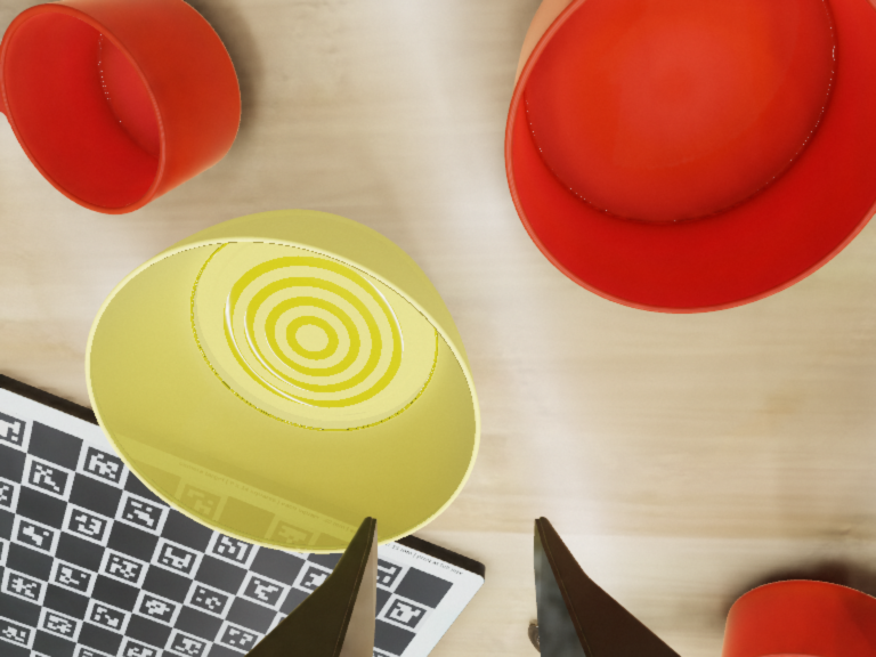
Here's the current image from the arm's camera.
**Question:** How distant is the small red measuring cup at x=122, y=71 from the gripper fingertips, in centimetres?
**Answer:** 16.1 centimeters

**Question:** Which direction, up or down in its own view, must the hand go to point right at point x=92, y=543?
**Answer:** down

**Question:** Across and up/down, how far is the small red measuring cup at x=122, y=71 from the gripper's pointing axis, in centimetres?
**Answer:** 9.5 centimeters left; 11.3 centimeters up

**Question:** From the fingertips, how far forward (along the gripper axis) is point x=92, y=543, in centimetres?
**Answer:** 14.5 centimeters

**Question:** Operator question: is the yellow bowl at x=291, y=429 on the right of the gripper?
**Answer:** no

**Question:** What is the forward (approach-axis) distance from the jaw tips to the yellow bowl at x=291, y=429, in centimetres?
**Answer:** 10.6 centimeters

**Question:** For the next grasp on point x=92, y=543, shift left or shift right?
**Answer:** left

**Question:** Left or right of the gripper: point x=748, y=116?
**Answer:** right

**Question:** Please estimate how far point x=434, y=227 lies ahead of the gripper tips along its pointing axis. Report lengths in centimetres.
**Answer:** 7.7 centimeters

